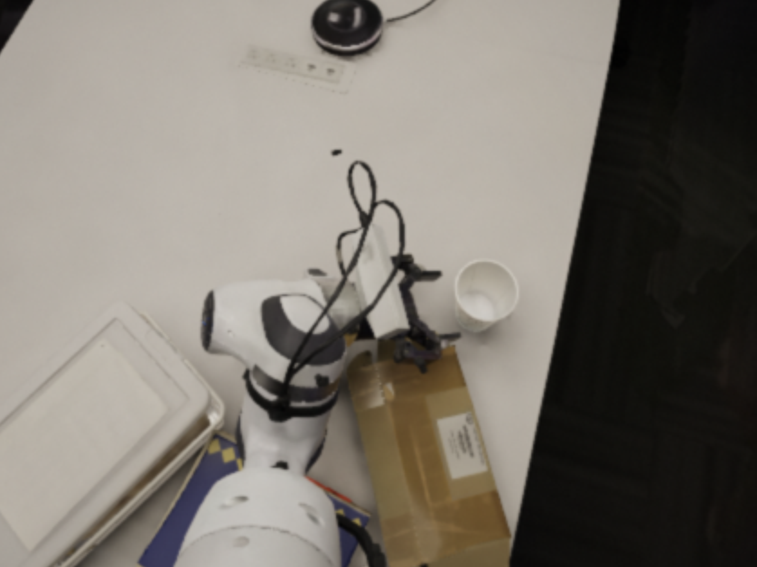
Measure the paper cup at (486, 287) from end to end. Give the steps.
True size ≈ 9.5 cm
Edge pixels: (486, 260), (486, 328)
Size in pixels = 328 - 260 = 68 px
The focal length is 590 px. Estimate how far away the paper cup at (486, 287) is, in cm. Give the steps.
Distance from the camera = focal length × true size / size in pixels = 590 × 9.5 / 68 = 82.4 cm
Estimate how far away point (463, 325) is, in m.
0.888
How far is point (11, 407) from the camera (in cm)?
74.8
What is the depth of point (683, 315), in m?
1.621
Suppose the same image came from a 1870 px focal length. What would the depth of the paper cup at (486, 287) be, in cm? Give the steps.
Distance from the camera = focal length × true size / size in pixels = 1870 × 9.5 / 68 = 261.2 cm
